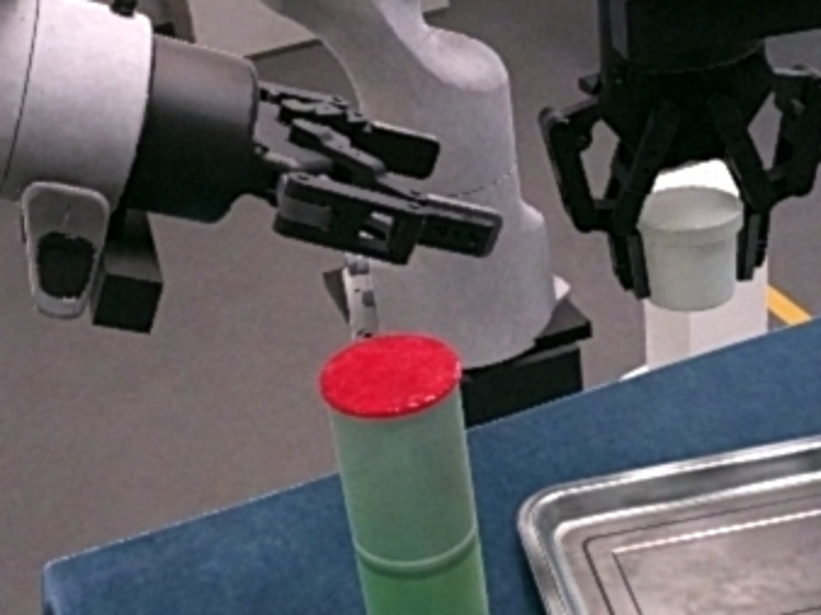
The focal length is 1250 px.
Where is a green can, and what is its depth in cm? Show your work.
Position in the image: (404, 482)
Edge pixels: (352, 534), (475, 510)
Size in pixels = √((475 − 352)² + (534 − 510)²) = 125 px
True size ≈ 6.5 cm
Depth = focal length × true size / size in pixels = 1250 × 6.5 / 125 = 65.0 cm
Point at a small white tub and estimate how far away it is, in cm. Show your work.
Position in the image: (693, 280)
Edge pixels: (648, 277), (735, 272)
Size in pixels = √((735 − 648)² + (277 − 272)²) = 87 px
True size ≈ 4.2 cm
Depth = focal length × true size / size in pixels = 1250 × 4.2 / 87 = 60.3 cm
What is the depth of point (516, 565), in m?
0.78
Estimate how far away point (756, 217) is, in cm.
60.7
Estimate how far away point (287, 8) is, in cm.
84.7
